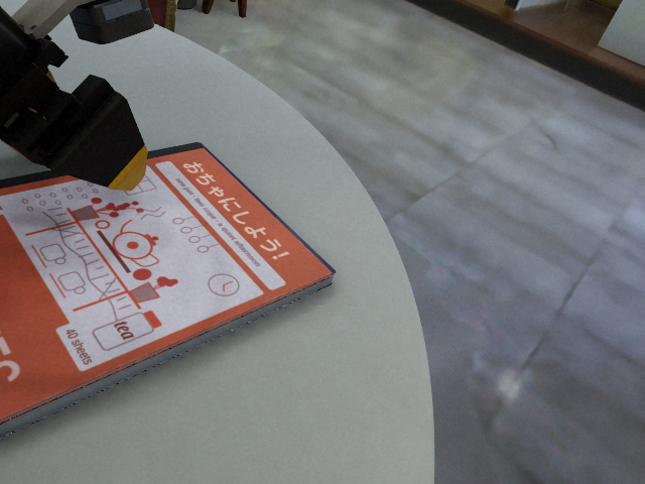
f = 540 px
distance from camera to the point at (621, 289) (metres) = 1.84
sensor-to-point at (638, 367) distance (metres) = 1.55
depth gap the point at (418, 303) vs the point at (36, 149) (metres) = 1.23
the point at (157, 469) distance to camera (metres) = 0.26
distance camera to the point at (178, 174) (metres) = 0.43
